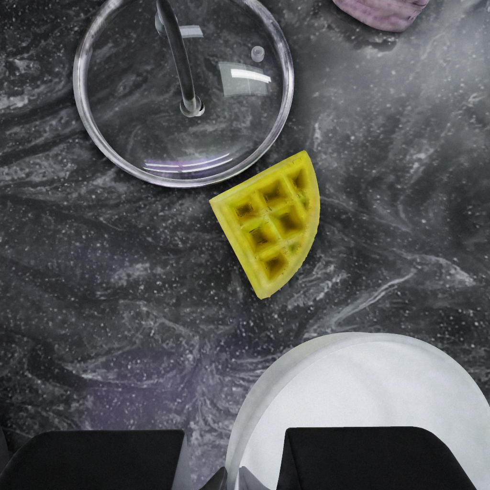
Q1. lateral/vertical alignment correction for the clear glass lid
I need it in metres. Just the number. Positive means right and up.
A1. -0.043, +0.160

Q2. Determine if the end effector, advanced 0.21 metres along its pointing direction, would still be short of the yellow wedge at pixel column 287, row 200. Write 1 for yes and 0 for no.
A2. 0

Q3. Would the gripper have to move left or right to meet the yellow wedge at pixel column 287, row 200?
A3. right

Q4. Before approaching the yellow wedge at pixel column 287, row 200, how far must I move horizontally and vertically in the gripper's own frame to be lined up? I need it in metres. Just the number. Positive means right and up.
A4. +0.039, +0.082

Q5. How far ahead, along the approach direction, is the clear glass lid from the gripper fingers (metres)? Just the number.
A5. 0.174

